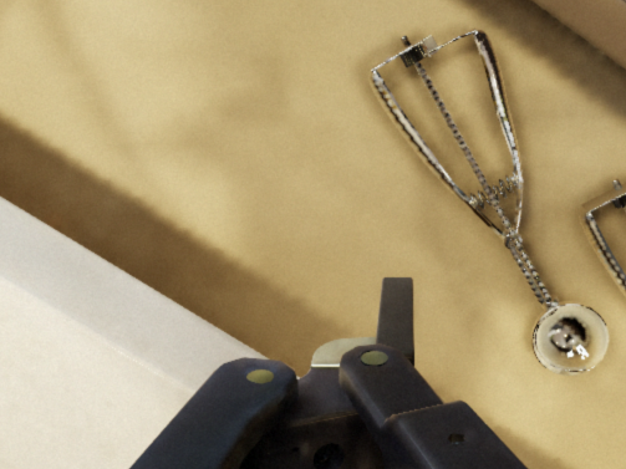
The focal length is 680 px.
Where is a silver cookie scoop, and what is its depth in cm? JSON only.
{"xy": [555, 338], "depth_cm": 39.4}
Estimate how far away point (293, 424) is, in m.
0.107
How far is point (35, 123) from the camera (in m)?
0.369
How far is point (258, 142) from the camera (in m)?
0.372
